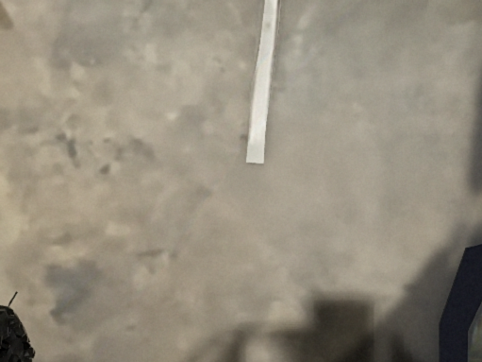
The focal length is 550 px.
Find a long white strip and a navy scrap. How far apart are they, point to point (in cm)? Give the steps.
Long white strip: pixel (267, 33), depth ≈ 37.1 cm
Navy scrap: pixel (452, 357), depth ≈ 38.1 cm
Offset across the image ≈ 25.8 cm
Depth offset = 38.1 - 37.1 = 1.0 cm
Straight-line distance = √(offset across the image² + depth offset²) = √(25.8² + 1.0²) = 25.8 cm
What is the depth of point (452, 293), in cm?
38.0
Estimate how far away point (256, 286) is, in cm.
38.0
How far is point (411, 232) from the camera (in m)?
0.38
